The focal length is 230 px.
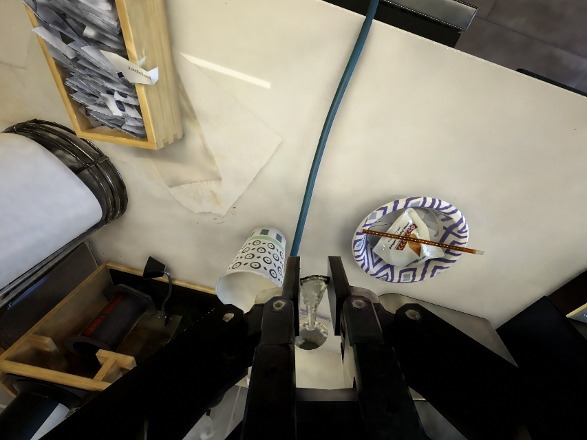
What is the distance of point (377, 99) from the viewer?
25.6 cm

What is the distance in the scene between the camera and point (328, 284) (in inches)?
5.06

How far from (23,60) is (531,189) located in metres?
0.637

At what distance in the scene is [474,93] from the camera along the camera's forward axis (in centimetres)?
24.0

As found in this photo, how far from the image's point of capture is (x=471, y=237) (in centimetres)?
33.7

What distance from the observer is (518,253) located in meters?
0.341

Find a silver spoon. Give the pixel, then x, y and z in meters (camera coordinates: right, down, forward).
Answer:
(315, 289), at (0.013, 0.039, 0.132)

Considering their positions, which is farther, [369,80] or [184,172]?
[184,172]

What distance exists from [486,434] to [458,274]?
38.6 cm

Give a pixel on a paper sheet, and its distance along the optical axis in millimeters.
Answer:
[210,148], 313 millimeters

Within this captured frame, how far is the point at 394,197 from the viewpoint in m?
0.318

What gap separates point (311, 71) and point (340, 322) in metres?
0.254

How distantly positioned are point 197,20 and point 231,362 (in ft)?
1.005

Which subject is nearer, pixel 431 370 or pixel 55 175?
pixel 431 370

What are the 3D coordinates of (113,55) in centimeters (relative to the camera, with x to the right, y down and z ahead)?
(-15.8, -14.6, 21.4)

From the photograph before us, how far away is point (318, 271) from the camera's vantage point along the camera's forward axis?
41.6cm

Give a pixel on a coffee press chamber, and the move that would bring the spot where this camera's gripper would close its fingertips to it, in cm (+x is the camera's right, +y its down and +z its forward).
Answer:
[122, 312], offset (-32.1, 13.8, 30.2)

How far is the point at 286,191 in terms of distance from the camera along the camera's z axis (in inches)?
13.20

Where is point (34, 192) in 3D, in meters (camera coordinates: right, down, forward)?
(-0.286, -0.030, 0.272)

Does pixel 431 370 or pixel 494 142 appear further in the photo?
pixel 494 142
